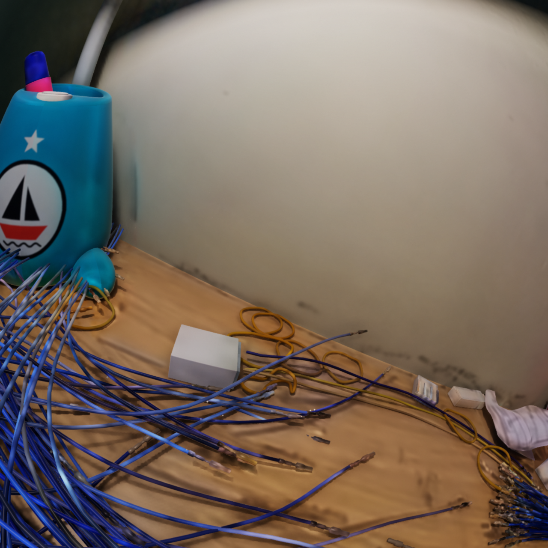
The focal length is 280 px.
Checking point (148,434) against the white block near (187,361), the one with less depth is point (148,434).
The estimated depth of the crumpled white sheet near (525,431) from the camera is 11.5 cm.
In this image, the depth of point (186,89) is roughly 17.2 cm.
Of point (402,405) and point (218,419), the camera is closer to point (218,419).
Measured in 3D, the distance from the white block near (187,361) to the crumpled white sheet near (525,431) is 23.3 cm.
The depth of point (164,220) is 21.2 cm.
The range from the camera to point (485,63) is 10.8 cm.
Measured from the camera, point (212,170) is 18.8 cm away.
